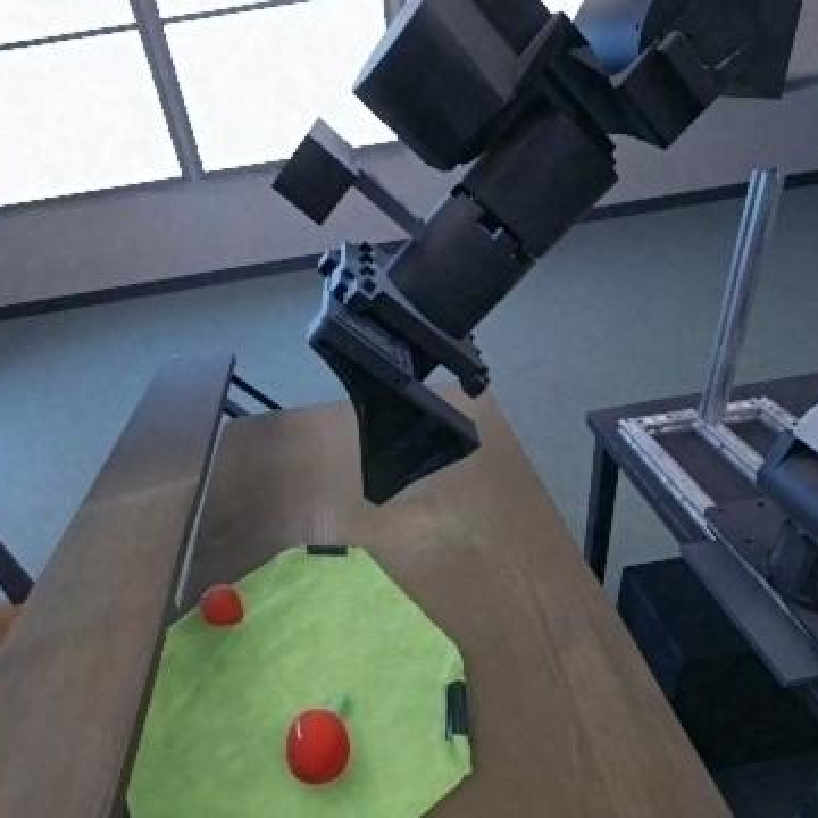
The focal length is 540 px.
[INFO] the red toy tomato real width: 48 millimetres
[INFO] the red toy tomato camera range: 404 millimetres
